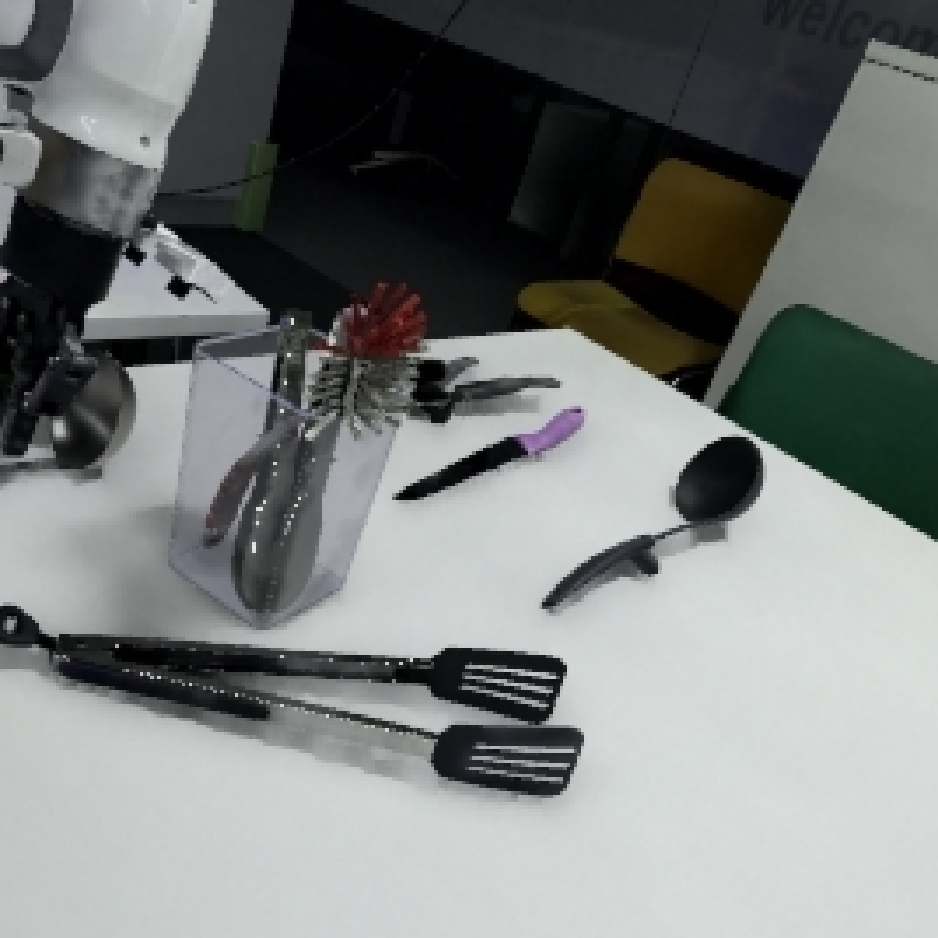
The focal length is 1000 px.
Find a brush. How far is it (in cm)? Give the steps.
Location: (383, 344)
Edge pixels: (359, 440), (376, 287)
Size in the image = √((376 - 359)² + (440 - 287)²) = 154 px
Actual size ≈ 8.1 cm
Depth = focal length · actual size / size in the image = 1000 · 8.1 / 154 = 52.6 cm
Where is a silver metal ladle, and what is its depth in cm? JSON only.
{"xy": [71, 435], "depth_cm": 78.6}
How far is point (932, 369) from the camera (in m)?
1.531
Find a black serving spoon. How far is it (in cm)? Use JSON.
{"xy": [712, 491], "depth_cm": 96.8}
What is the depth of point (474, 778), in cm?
57.9
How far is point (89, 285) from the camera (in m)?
0.664
